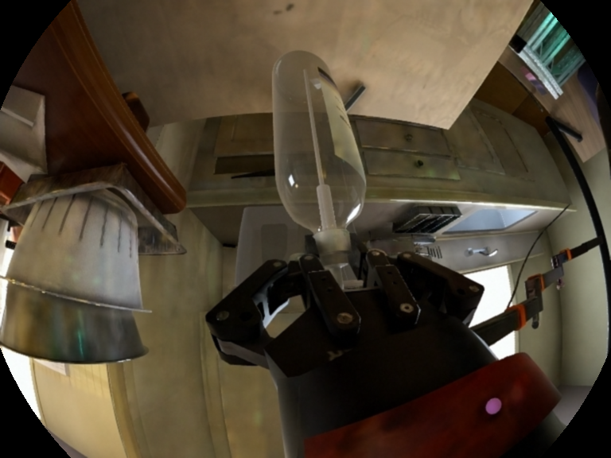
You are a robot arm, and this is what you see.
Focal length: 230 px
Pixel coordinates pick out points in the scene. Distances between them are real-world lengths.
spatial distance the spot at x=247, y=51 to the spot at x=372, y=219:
30.3 inches
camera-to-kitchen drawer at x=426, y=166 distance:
30.8 inches
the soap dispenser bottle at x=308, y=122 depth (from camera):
6.0 inches
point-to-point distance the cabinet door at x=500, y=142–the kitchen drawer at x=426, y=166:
32.1 inches
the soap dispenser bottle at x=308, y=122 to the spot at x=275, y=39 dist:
7.5 inches
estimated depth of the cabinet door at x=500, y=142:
37.8 inches
